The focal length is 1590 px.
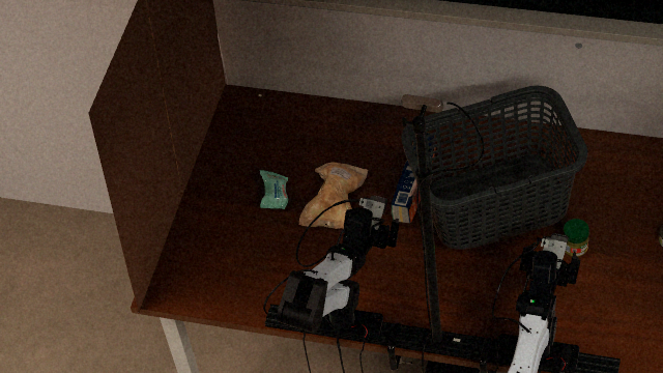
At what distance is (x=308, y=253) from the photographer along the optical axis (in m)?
4.222

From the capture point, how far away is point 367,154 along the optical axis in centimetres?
441.5

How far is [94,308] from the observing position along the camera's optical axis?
509.5 cm

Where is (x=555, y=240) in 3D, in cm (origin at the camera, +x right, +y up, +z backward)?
(54.2, -13.2, -383.6)

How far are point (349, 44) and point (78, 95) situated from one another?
0.973m

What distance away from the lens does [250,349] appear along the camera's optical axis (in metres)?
4.936

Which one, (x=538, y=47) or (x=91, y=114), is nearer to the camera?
(x=91, y=114)

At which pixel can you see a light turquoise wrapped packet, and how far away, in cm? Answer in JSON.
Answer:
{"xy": [276, 180], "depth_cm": 433.5}

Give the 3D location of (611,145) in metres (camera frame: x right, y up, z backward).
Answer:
(0.768, 0.112, -4.348)

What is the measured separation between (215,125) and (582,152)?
1.114m

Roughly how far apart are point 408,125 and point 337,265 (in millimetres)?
491

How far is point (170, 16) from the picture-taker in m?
4.005

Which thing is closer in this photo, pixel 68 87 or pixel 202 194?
pixel 202 194

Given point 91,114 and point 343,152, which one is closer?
point 91,114

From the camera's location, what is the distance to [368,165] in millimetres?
4391

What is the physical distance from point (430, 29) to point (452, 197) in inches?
17.84

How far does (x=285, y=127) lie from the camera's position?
4.508 metres

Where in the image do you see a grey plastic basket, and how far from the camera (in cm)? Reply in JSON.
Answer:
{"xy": [524, 181], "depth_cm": 394.8}

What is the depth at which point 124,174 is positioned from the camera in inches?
151.68
